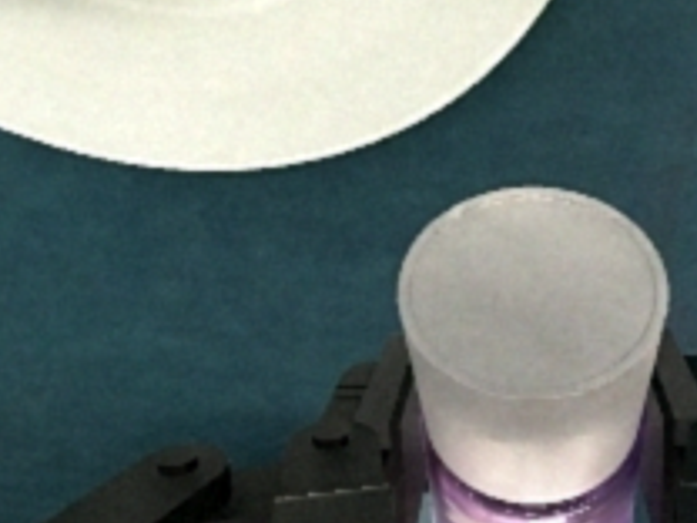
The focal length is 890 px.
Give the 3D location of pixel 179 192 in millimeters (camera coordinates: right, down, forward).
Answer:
(-52, -22, 292)

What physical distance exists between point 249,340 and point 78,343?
2.54 inches

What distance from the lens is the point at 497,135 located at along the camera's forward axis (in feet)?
0.860

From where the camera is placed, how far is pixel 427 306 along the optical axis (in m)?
0.110

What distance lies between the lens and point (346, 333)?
336 mm

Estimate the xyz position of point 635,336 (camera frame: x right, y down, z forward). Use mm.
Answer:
(34, 9, 102)

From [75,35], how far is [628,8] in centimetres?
14.5

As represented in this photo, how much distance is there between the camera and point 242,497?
11.5 centimetres

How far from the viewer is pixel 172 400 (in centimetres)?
37.7

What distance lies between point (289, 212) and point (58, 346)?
0.392 ft

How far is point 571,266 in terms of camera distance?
11.0 cm

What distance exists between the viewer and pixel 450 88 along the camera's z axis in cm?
22.9

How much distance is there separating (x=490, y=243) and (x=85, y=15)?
0.538 feet

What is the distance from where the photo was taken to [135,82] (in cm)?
25.0

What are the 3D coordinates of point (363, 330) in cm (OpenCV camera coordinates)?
(0.7, 2.6, 33.4)

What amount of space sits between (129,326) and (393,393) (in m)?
0.230

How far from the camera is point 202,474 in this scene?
0.112 m
